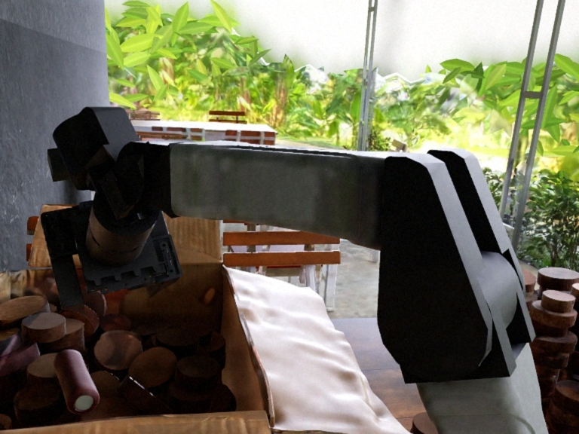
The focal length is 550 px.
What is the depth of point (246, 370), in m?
0.717
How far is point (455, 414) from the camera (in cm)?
31.7
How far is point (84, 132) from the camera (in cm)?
48.6
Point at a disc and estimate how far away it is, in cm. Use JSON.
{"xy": [200, 368], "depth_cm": 67.5}
